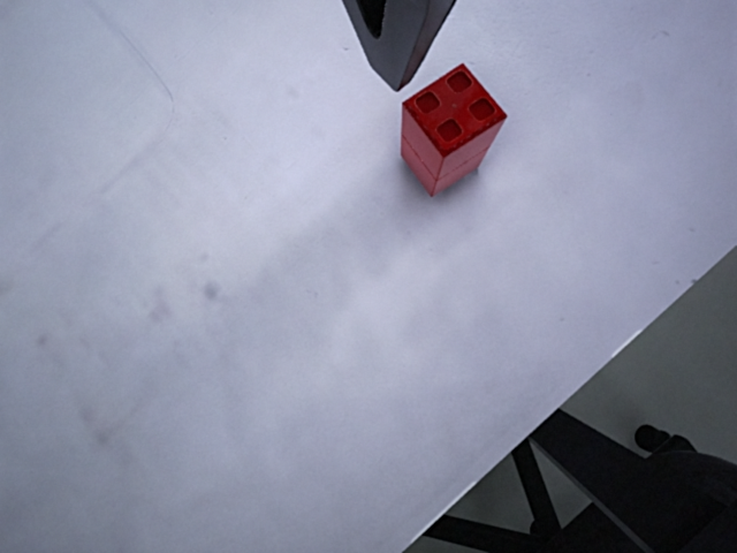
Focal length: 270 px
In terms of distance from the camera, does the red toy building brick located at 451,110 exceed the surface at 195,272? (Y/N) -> N
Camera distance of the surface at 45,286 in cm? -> 16.6
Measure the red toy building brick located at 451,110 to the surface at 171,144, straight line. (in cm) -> 16.8
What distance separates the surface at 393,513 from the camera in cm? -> 13.1
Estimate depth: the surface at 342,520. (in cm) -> 13.3
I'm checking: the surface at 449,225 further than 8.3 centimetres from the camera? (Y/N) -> Y
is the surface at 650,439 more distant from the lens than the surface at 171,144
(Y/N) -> Y
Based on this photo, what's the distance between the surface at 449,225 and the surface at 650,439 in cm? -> 81.1
